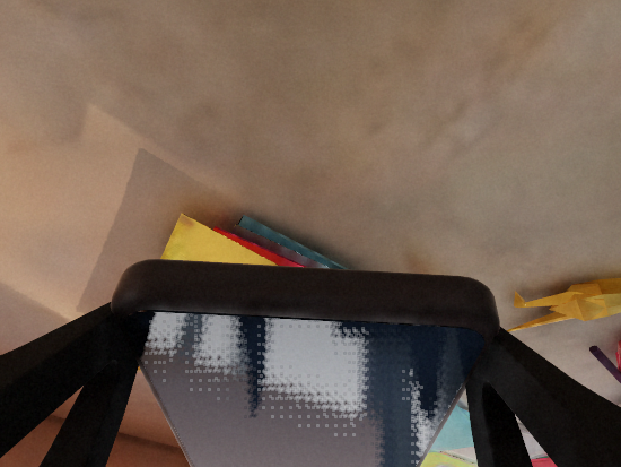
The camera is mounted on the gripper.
**closest to cam between the spot at [445, 446] and the yellow paper crane at pixel [589, 303]?**
the yellow paper crane at pixel [589, 303]

**I need to know which is nearer the camera, the spot at [211, 318] or the origami sheets at pixel [263, 241].**
the spot at [211, 318]

**What's the range from the camera to the spot at [488, 253]? Use mm.**
about 247 mm

**Q: distance between the origami sheets at pixel [263, 241] and the spot at [612, 13]? Use mm.**
about 165 mm

**Find the distance between the spot at [373, 362] and the camera. Use mm.**
about 107 mm

